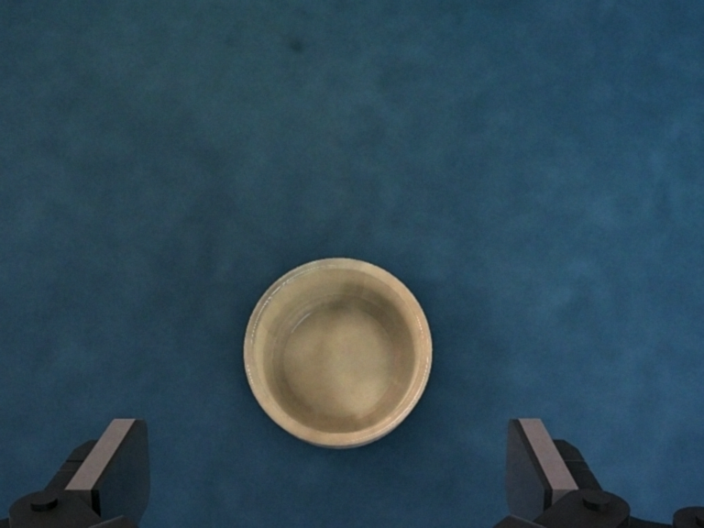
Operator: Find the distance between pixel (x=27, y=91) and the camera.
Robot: 0.315 metres
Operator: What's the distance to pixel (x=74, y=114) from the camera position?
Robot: 0.313 metres
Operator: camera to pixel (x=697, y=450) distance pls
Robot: 0.285 metres
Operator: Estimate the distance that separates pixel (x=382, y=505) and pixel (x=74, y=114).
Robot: 0.183 metres
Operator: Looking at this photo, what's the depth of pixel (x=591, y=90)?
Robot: 0.315 metres
